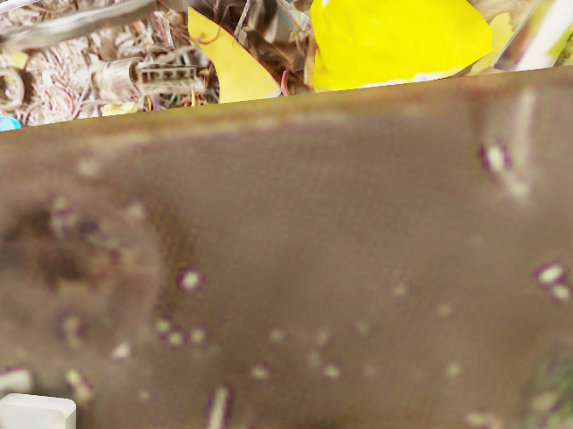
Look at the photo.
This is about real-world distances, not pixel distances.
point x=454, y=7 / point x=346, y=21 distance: 10 cm
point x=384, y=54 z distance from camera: 46 cm
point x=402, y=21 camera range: 44 cm
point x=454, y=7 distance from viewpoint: 42 cm
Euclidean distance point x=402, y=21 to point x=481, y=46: 8 cm
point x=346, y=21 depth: 45 cm
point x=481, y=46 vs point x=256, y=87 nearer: point x=481, y=46
